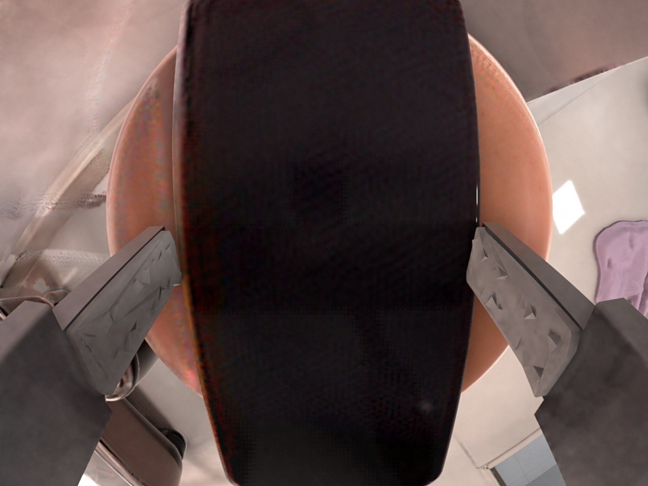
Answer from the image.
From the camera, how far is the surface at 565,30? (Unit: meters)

0.128 meters

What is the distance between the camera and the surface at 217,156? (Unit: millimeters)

71 millimeters

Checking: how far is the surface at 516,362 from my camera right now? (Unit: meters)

0.315 meters

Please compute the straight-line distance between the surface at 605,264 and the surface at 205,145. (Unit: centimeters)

43.5 centimeters

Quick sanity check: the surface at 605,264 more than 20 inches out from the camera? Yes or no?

no

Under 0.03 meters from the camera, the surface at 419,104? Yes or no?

no

